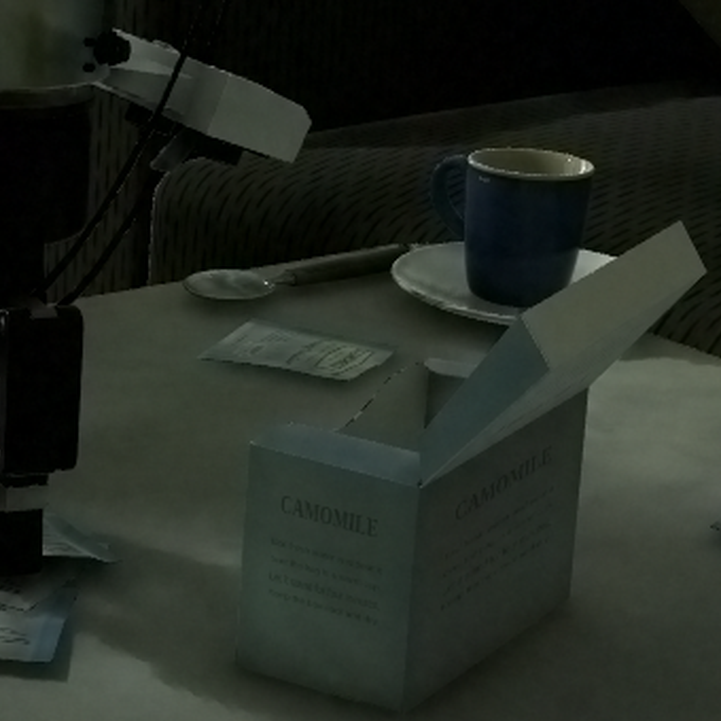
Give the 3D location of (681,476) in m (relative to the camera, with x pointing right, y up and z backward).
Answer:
(0.135, -0.049, -1.238)

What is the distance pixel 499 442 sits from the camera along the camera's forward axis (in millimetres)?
1007

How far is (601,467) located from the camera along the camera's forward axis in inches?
48.85

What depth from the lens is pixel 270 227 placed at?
1.732m

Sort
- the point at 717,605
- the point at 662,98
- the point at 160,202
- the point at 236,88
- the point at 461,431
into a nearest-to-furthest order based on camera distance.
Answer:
the point at 461,431 < the point at 236,88 < the point at 717,605 < the point at 160,202 < the point at 662,98

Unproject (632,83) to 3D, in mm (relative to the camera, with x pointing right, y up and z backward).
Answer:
(197, 200, -2125)

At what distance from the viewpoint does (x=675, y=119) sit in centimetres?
185.6

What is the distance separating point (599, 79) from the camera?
209.7cm

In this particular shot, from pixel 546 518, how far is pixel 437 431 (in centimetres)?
12.2

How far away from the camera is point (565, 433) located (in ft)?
3.465

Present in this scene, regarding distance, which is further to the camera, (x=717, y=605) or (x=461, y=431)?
(x=717, y=605)

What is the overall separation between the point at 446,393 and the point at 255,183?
2.236 feet

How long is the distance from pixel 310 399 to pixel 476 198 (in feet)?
0.579

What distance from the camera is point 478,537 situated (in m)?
1.007

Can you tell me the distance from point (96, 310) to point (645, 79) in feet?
2.688

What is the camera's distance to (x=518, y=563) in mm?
1043

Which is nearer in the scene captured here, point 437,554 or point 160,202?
point 437,554
